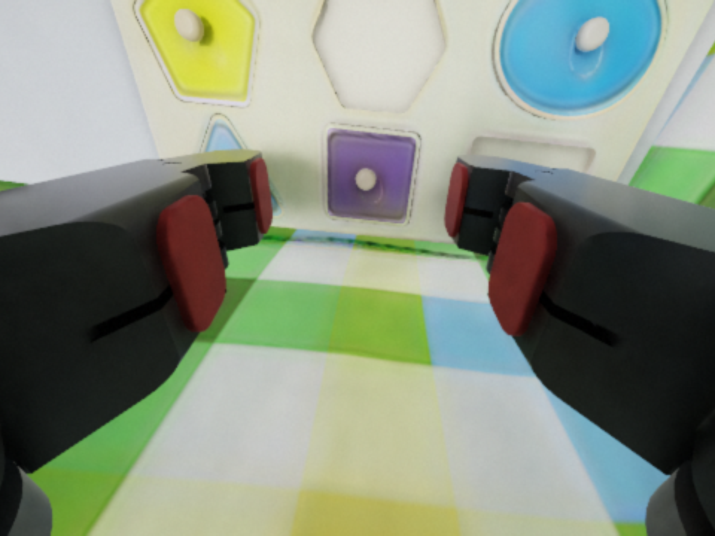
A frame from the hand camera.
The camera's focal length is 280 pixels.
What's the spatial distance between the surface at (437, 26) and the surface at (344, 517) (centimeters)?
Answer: 21.5 centimeters
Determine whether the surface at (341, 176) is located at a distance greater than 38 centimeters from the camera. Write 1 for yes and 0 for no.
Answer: 0
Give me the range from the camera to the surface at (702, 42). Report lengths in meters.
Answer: 0.144 meters
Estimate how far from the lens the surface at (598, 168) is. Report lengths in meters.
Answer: 0.172 meters
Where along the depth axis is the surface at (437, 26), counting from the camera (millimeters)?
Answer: 146 millimeters
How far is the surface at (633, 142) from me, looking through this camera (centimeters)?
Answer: 16.3 centimeters
